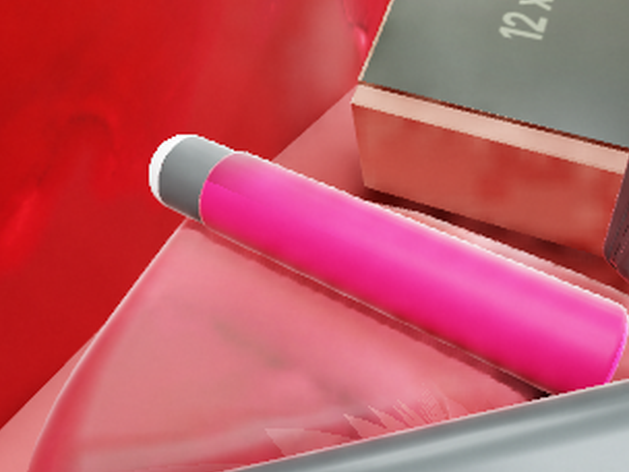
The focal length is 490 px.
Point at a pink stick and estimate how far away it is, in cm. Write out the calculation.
Position in the image: (447, 301)
Edge pixels: (149, 171), (618, 362)
Size in pixels = √((618 - 149)² + (362 - 171)²) = 506 px
Physical size ≈ 8.4 cm
Depth = focal length · physical size / size in pixels = 490 · 8.4 / 506 = 8.1 cm
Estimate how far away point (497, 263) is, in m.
0.076
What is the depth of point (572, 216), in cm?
16.6
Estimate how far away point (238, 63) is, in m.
0.170
